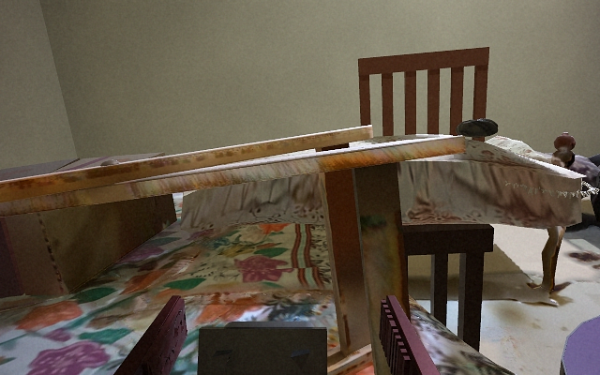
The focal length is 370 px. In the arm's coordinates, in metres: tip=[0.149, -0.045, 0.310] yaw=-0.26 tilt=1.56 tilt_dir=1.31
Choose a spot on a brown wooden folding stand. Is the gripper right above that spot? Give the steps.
Brown wooden folding stand: at (374, 192)
Spot straight below the gripper: below the picture
Offset right in the picture ≈ 0.075 m
Offset up in the picture ≈ 0.162 m
Picture right, in the arm's axes = (cos(yaw), sin(yaw)) = (cos(-0.26), sin(-0.26)) = (0.966, -0.257)
Picture up, in the arm's axes = (-sin(yaw), cos(yaw)) = (0.257, 0.966)
Move = offset right × picture right + offset up × picture up = 0.075 × (0.966, -0.257) + 0.162 × (0.257, 0.966) = (0.114, 0.137) m
New position = tip + move = (0.149, -0.045) + (0.114, 0.137) = (0.263, 0.092) m
Length of the move = √(0.114² + 0.137²) = 0.178 m
Lined up (within 0.02 m)? 0.178 ≥ 0.02, so no
